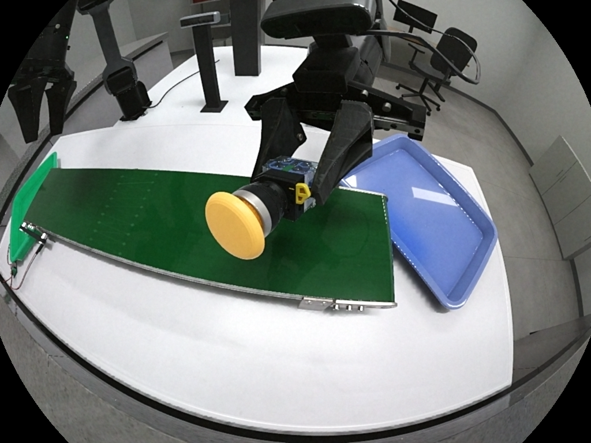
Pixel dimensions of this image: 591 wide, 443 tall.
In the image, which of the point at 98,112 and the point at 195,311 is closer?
the point at 195,311

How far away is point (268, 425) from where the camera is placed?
18.6 cm

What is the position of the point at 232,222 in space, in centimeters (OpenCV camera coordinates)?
(-2.8, 0.1, 9.5)

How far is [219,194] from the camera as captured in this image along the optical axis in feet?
0.313

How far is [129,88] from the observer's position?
0.393 m

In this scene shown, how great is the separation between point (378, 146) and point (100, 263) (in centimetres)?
56.2

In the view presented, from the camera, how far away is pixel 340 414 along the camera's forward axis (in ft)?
0.653

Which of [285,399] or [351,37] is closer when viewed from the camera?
[351,37]

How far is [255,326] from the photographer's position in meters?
0.255

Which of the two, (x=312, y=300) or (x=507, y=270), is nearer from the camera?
(x=312, y=300)

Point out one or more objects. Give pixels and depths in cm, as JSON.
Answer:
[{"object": "push button", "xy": [241, 227], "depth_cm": 9.3}]

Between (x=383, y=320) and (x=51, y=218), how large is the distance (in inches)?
23.49

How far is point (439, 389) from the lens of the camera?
209 millimetres

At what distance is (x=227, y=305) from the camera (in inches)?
10.42

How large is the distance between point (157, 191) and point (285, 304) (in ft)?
0.779

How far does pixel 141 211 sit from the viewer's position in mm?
247

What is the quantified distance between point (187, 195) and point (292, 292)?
183mm

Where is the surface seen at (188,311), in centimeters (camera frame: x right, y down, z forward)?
(-14.5, 12.2, 25.4)
